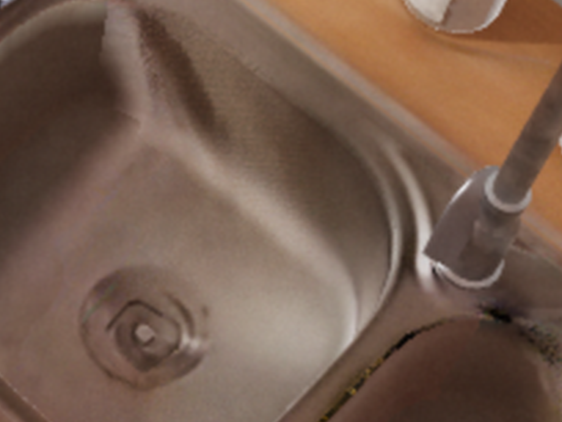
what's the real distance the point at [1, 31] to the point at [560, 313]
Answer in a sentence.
The Euclidean distance from the point at [1, 31] to the point at [560, 313] measures 1.6 feet.
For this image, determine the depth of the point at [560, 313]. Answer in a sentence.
The estimated depth of the point at [560, 313] from the camera is 4.7 feet.
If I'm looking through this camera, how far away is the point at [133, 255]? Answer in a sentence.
Looking through the camera, the point at [133, 255] is about 5.2 feet away.
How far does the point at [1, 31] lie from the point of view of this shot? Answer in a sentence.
Looking through the camera, the point at [1, 31] is about 4.8 feet away.
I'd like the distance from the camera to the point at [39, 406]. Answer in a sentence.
The estimated depth of the point at [39, 406] from the camera is 4.9 feet.
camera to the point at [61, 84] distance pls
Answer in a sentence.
The point at [61, 84] lies at roughly 5.2 feet from the camera.
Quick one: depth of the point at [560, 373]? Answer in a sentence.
The depth of the point at [560, 373] is 4.7 feet.
